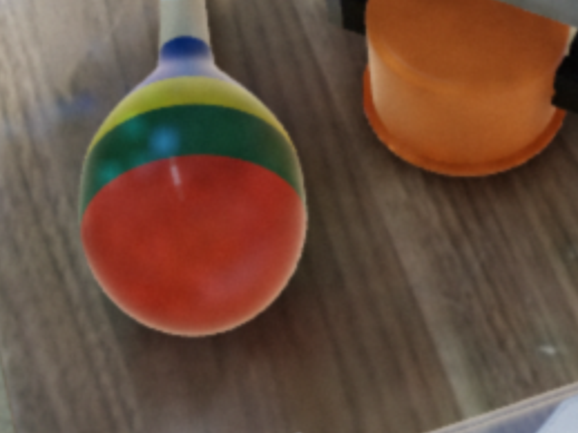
Q: Depth to the maraca located at (206, 152), please. Tell me briefly.
A: Depth: 0.31 m.
Q: For my depth test, please say which of the surface at (489, 54) and the surface at (300, 45) is the farther object. Tell me briefly.
A: Probably the surface at (300, 45).
Q: i need the depth for the surface at (284, 3)
Tell me briefly.
A: 0.41 m, roughly.
Q: Guess how far the surface at (313, 68) is from the lens. Answer in a sentence.
A: It's 0.39 m away.
Q: depth of the surface at (454, 119)
Answer in a sentence.
A: I'd say 0.34 m.
Q: Tell me how far into the scene the surface at (454, 157) sits, measured from the camera. Tell me briefly.
A: Around 0.36 m.
Q: Looking at this photo, what's the depth of the surface at (114, 275)? Answer in a sentence.
A: The depth is 0.32 m.
